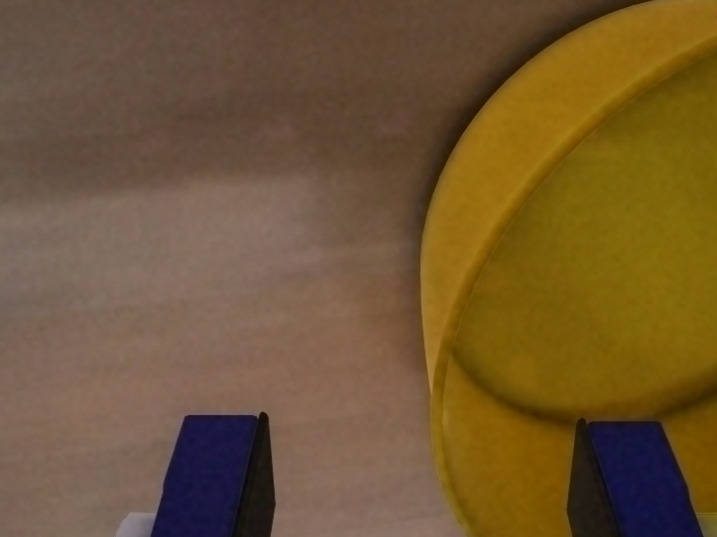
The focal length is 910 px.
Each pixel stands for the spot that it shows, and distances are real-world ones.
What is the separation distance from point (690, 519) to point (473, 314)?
83 mm

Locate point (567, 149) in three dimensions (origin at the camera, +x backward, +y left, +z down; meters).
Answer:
(-0.121, -0.028, -0.016)

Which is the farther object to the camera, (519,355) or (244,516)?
(519,355)

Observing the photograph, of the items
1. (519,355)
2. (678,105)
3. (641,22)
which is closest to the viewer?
(641,22)

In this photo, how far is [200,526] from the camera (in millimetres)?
111

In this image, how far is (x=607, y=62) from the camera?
0.441 ft

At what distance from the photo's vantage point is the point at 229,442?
126 mm

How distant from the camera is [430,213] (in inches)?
6.70

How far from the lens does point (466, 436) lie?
17.3cm

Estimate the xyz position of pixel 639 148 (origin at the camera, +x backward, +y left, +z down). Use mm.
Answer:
(-177, -55, -24)

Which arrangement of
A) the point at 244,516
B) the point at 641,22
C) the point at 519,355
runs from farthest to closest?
the point at 519,355 > the point at 641,22 > the point at 244,516

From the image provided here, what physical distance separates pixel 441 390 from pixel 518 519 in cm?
4.9

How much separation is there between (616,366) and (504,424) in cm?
3.0

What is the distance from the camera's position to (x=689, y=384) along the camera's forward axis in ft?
0.69

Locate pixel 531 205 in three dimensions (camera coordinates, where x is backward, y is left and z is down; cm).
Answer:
(-17.9, -3.4, -1.2)

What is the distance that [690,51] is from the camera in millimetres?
118

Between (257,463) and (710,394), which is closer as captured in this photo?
(257,463)

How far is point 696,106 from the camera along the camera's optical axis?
0.17m

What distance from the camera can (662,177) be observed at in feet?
0.59

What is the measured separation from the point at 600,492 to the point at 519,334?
0.08 meters
